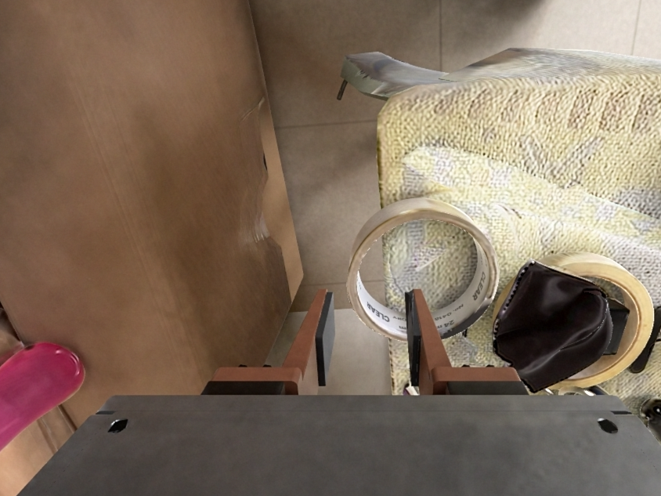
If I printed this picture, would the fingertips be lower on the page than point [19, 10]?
Yes.
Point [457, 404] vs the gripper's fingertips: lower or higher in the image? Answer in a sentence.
In the image, point [457, 404] appears lower than the gripper's fingertips.
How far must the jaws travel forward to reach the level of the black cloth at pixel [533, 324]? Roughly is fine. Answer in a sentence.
Along the gripper's pointing direction, the black cloth at pixel [533, 324] lies ahead of the fingertips by 4 cm.
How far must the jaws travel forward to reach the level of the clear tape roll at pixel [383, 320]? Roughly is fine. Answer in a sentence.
Along the gripper's pointing direction, the clear tape roll at pixel [383, 320] lies ahead of the fingertips by 5 cm.
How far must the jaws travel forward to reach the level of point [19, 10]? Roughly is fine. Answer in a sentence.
Along the gripper's pointing direction, point [19, 10] lies ahead of the fingertips by 22 cm.
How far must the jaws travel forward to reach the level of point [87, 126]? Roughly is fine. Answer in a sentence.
Along the gripper's pointing direction, point [87, 126] lies ahead of the fingertips by 22 cm.
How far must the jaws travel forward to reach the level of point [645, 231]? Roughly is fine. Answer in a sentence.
Along the gripper's pointing direction, point [645, 231] lies ahead of the fingertips by 7 cm.
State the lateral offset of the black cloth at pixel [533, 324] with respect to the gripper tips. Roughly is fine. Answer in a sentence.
Centering the tool tip on the black cloth at pixel [533, 324] calls for a sideways translation of 10 cm right.
